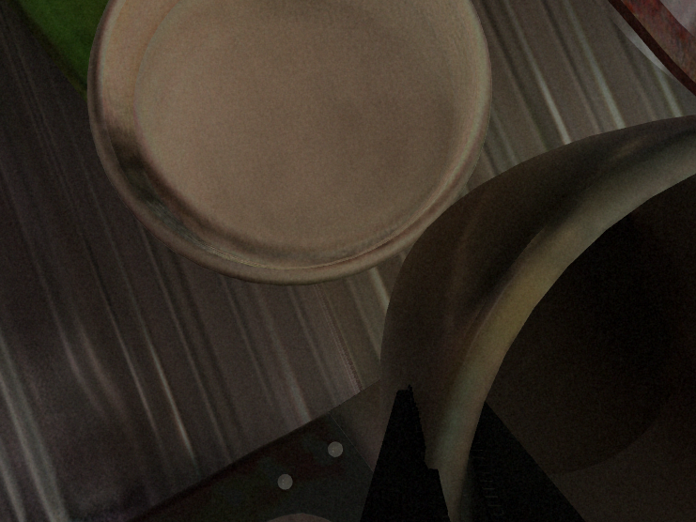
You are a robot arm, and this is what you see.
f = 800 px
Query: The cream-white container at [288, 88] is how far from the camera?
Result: 0.243 m
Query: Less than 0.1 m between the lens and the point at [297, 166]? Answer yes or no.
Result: no
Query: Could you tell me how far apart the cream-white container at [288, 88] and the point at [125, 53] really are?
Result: 0.049 m
